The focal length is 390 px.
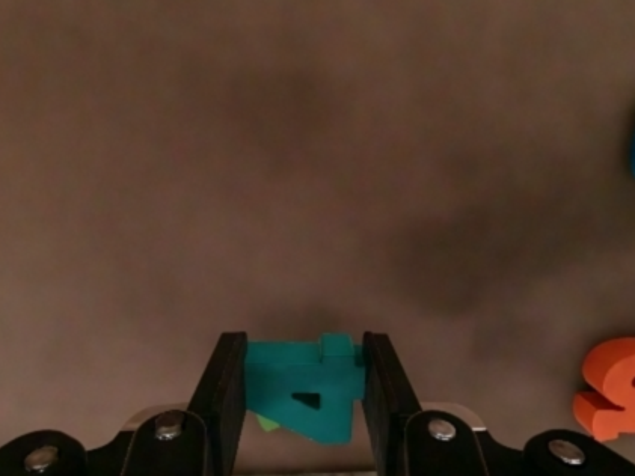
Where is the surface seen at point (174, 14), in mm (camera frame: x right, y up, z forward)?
(-47, 72, 131)

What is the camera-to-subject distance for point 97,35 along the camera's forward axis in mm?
132

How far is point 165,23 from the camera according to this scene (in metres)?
0.132

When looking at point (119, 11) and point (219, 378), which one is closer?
point (219, 378)

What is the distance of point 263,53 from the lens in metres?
0.134

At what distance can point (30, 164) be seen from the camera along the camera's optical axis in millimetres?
140

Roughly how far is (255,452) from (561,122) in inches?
7.01

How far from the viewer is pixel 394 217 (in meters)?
0.147

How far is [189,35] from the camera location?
0.132 m

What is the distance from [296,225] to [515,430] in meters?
0.131

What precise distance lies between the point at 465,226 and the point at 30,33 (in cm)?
16.3

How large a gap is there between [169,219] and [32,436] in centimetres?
9.3

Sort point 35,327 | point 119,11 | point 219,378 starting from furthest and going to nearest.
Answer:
point 35,327 > point 119,11 > point 219,378

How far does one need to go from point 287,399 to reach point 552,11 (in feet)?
0.486

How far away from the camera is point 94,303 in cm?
15.1

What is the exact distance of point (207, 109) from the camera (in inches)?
5.40

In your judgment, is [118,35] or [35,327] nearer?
[118,35]

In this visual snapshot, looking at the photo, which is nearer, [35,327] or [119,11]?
[119,11]

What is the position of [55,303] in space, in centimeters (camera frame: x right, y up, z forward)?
(-10.4, -2.6, 15.1)

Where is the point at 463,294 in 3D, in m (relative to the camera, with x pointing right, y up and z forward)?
(0.057, -0.023, 0.154)

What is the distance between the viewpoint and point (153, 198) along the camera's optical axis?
14.3 cm

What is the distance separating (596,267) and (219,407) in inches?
5.91

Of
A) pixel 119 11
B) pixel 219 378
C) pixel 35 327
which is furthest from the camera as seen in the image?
pixel 35 327
